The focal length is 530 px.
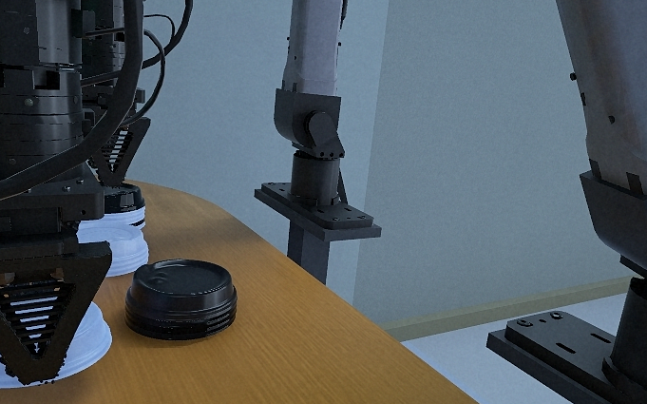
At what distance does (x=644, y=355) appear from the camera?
0.300m

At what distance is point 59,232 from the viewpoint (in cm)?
25.2

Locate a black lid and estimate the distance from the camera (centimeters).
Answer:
(162, 289), 38.2 centimeters

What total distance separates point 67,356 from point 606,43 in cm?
31.6

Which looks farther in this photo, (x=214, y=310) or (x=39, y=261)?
(x=214, y=310)

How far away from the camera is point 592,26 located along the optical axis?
0.255 m

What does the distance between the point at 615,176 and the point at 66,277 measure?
11.25 inches

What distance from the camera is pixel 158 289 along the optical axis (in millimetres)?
380

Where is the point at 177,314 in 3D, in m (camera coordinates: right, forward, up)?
(-0.101, 0.366, -0.078)

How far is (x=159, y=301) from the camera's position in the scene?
367 mm

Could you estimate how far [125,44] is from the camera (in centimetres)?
17.0

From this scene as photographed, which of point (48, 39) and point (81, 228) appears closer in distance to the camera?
point (48, 39)

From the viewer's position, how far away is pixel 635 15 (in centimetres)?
24.4

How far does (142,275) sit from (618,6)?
1.129 ft

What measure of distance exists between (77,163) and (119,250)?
0.304 metres

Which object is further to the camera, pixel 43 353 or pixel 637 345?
pixel 637 345

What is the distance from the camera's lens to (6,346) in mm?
252

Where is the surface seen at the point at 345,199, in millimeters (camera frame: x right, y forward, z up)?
(29, 701, 4)
